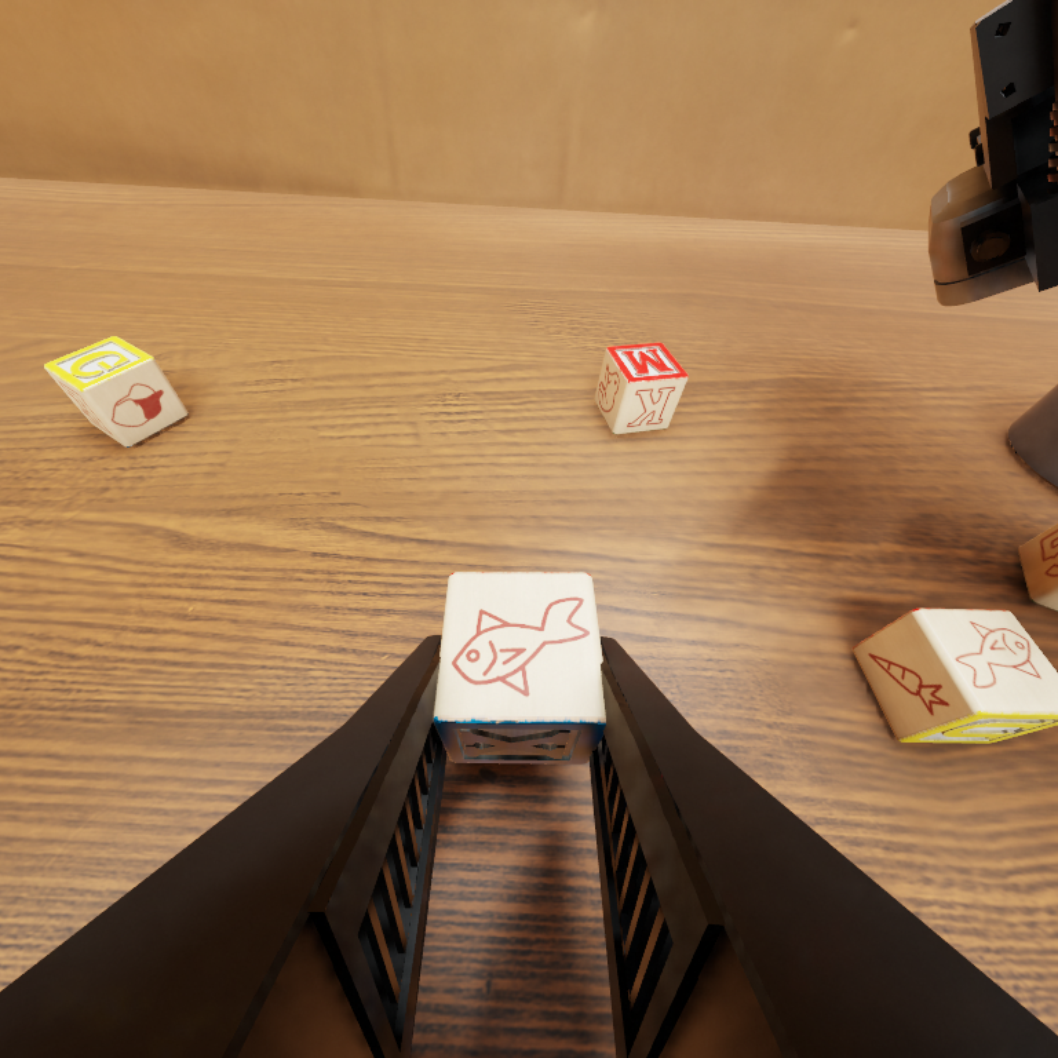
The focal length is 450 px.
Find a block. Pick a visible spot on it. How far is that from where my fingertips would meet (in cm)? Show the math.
Where the fingertips would meet: at (519, 661), depth ≈ 9.8 cm
Block: at (517, 682), depth ≈ 7.8 cm
Forward = object depth - fingertip depth = 7.8 - 9.8 = -2.0 cm
Right of the fingertips ≈ -0.1 cm
Down from the fingertips ≈ -0.2 cm
Total distance = √(forward² + right² + down²) = √((-2.0)² + (-0.1)² + (-0.2)²) = 2.0 cm
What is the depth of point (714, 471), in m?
0.206
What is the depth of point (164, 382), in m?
0.197
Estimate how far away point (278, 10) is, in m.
0.320
